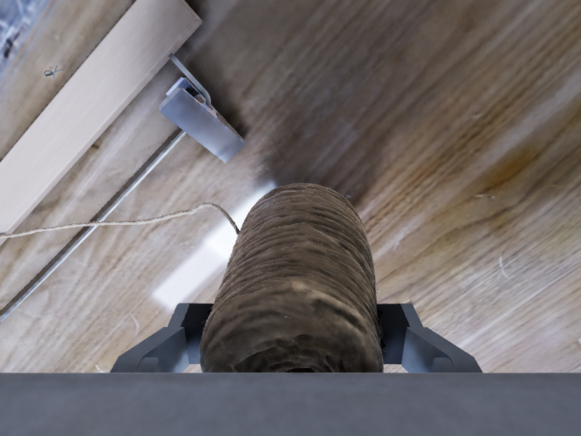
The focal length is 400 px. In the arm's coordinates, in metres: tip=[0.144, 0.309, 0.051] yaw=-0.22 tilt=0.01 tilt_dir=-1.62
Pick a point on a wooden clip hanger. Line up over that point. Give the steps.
Wooden clip hanger: at (132, 66)
Spot straight below the gripper: (292, 213)
Offset right in the image ≈ -0.086 m
Offset up in the image ≈ 0.092 m
Image right, in the arm's axes = (cos(yaw), sin(yaw)) = (cos(-0.22), sin(-0.22)) = (0.976, -0.218)
Image up, in the arm's axes = (-sin(yaw), cos(yaw)) = (0.218, 0.976)
Move = offset right × image right + offset up × image up = -0.086 × (0.976, -0.218) + 0.092 × (0.218, 0.976) = (-0.064, 0.109) m
Goal = tip + move = (0.144, 0.309) + (-0.064, 0.109) = (0.080, 0.418) m
Distance to move = √((-0.064)² + 0.109²) = 0.126 m
Already lined up (within 0.02 m)? 0.126 ≥ 0.02, so no
